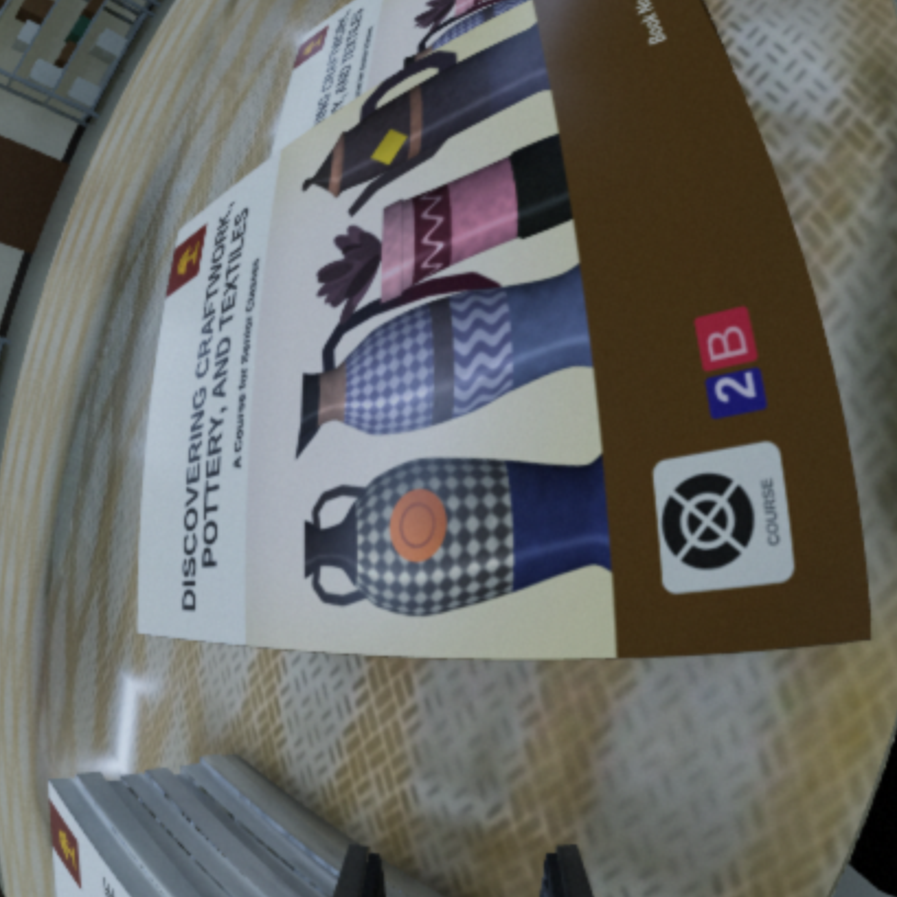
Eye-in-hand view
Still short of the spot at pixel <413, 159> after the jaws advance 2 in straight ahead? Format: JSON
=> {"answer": true}
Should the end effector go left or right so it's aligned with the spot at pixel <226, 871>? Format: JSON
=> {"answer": "left"}
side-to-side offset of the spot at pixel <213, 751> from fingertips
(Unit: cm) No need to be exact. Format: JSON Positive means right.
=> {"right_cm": -16}
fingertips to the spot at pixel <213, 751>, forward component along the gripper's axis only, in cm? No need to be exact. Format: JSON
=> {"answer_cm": 22}
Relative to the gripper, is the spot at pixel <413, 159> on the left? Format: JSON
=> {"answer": true}
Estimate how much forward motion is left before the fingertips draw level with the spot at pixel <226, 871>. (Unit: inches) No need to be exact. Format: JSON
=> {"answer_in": 4}
